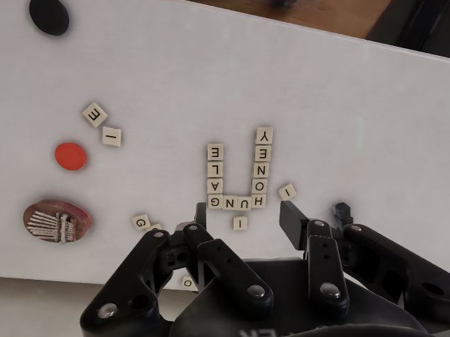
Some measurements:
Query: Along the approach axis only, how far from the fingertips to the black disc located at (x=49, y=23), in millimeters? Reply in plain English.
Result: Estimated 96 mm.
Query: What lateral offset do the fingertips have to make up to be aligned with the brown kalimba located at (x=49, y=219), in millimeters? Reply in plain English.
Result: From here, 210 mm to the left.
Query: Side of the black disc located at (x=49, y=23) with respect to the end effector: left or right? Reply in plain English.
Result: left
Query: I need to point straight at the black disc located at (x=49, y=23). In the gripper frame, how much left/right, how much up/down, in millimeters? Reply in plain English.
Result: Shift 172 mm to the left and 155 mm up.
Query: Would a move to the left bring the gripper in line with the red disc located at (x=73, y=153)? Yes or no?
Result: Yes.
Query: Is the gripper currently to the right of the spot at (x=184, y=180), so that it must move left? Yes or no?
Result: Yes.
